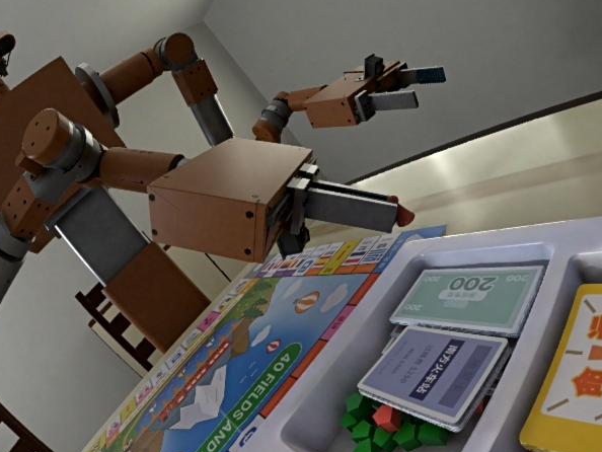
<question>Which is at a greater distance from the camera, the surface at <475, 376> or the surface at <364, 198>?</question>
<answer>the surface at <364, 198></answer>
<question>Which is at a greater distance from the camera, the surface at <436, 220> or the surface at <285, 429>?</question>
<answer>the surface at <436, 220></answer>
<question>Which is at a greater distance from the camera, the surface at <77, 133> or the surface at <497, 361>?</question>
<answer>the surface at <77, 133></answer>
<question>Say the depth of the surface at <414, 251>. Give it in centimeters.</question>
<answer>approx. 22.3 centimeters</answer>
